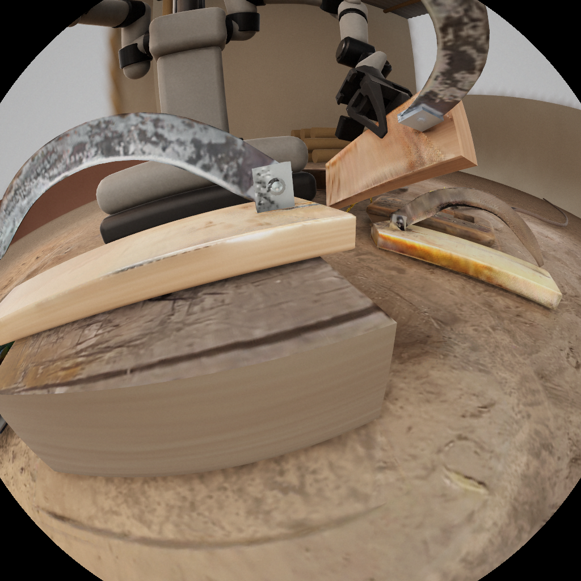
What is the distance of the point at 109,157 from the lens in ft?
0.347

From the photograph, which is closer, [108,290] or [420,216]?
[108,290]

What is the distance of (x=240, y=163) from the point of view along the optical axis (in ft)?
0.448

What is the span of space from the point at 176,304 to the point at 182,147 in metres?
0.098

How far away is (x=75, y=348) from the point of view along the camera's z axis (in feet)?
0.317

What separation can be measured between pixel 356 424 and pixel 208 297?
0.129 m

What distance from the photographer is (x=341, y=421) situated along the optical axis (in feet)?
0.433

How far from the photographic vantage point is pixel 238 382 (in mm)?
89

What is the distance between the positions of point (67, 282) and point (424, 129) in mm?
325

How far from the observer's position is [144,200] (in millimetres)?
391

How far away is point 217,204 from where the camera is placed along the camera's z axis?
1.425 ft

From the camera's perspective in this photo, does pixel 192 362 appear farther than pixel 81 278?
No

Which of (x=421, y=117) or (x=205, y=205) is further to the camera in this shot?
(x=205, y=205)

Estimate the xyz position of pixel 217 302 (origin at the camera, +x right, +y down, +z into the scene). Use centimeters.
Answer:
(-3.9, 0.6, 12.2)

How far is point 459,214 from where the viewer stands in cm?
42.3

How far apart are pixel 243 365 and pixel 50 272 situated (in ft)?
0.715

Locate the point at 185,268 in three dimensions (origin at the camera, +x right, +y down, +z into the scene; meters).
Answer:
(-0.059, -0.012, 0.124)
